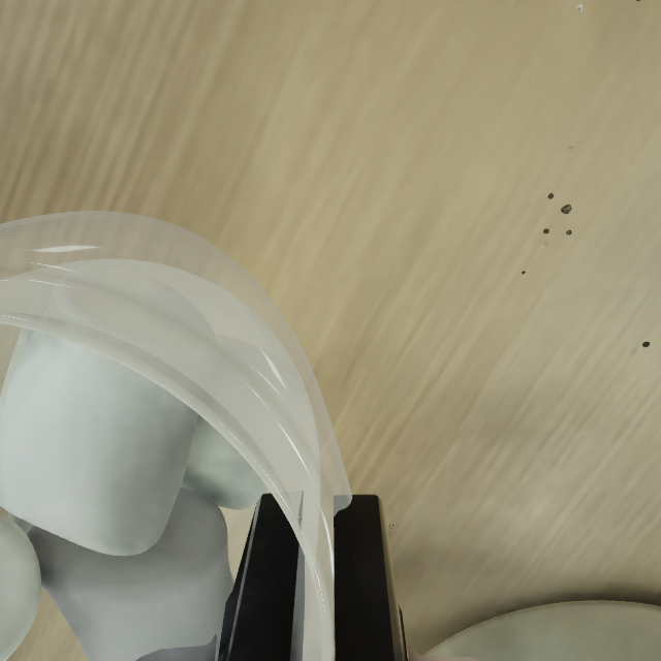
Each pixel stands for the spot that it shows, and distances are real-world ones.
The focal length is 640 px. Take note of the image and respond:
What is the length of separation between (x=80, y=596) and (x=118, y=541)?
24 mm

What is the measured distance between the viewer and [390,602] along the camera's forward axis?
72 millimetres

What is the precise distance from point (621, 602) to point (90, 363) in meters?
0.188

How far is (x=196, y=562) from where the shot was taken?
0.347ft

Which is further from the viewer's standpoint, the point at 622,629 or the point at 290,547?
the point at 622,629

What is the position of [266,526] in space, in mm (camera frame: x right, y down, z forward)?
(-8, 25, 83)

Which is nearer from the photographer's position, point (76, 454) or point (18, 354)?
point (76, 454)

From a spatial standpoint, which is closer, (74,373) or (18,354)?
(74,373)

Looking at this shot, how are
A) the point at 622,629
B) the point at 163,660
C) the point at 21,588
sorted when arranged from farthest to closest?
the point at 622,629, the point at 21,588, the point at 163,660

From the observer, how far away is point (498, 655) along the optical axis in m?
0.190

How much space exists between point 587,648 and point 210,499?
129mm

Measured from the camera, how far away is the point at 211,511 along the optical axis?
115 mm

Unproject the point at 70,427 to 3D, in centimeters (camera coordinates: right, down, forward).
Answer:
(-3.2, 1.2, 7.9)

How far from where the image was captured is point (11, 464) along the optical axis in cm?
8.1

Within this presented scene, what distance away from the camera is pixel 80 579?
10.1 centimetres

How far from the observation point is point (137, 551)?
0.288ft

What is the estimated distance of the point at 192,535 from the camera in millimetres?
110

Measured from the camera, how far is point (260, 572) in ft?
0.245

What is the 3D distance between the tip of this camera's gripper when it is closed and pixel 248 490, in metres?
0.026

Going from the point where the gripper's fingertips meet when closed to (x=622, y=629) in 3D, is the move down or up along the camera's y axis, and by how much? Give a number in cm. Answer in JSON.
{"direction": "down", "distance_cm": 5.5}

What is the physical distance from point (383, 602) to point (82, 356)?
4.6 cm

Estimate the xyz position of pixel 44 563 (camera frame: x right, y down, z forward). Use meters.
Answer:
(-0.046, 0.038, 0.104)

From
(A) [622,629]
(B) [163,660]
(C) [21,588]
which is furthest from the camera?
(A) [622,629]

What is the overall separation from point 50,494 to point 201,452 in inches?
1.40

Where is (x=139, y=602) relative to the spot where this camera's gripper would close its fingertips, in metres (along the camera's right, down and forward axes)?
(-0.028, 0.010, 0.005)

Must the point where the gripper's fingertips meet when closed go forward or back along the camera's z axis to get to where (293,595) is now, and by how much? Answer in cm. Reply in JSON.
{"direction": "back", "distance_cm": 2.5}
